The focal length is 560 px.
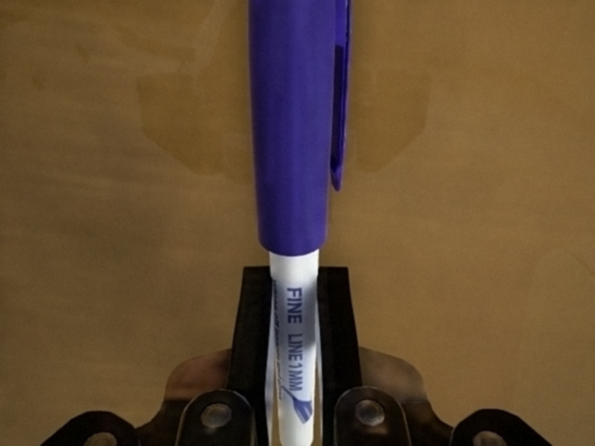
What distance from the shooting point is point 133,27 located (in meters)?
0.127

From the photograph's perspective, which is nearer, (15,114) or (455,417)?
(15,114)

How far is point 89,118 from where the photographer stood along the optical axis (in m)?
0.138

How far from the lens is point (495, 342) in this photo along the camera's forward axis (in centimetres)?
18.1

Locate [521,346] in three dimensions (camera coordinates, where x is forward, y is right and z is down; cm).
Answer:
(18.2, 7.2, 4.0)

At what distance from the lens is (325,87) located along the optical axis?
0.098 metres

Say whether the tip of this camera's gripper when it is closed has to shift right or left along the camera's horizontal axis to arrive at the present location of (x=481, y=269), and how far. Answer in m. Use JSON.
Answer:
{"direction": "right", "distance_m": 0.055}

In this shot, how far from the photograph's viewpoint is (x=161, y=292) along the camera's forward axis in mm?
167

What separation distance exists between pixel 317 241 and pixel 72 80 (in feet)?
0.231

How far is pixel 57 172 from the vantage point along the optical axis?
0.146 metres

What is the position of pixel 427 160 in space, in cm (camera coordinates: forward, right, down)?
(14.6, 3.4, -1.6)

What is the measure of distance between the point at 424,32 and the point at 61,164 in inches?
3.75

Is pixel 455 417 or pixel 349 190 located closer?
pixel 349 190

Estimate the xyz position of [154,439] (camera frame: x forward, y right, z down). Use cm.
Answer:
(9.5, -2.4, 3.7)

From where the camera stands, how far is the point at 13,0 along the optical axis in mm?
123

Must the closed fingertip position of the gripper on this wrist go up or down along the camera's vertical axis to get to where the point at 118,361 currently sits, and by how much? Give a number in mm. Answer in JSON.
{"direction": "down", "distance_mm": 27}

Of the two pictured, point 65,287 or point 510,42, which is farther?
point 65,287

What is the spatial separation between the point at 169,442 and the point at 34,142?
0.086 m

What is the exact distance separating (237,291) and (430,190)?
0.063 m

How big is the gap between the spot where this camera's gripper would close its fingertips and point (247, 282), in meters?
0.016

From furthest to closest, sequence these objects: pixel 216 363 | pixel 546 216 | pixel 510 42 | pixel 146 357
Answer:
pixel 146 357, pixel 546 216, pixel 510 42, pixel 216 363

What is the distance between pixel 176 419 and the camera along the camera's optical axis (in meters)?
0.099

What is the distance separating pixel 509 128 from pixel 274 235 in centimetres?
7.0

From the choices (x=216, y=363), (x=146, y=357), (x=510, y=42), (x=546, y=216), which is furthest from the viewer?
(x=146, y=357)

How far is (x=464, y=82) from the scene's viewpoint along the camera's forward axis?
0.444ft

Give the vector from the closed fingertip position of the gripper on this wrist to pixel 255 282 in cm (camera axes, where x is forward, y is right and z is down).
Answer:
(-1.2, -0.9, -0.5)

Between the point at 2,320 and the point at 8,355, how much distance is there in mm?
15
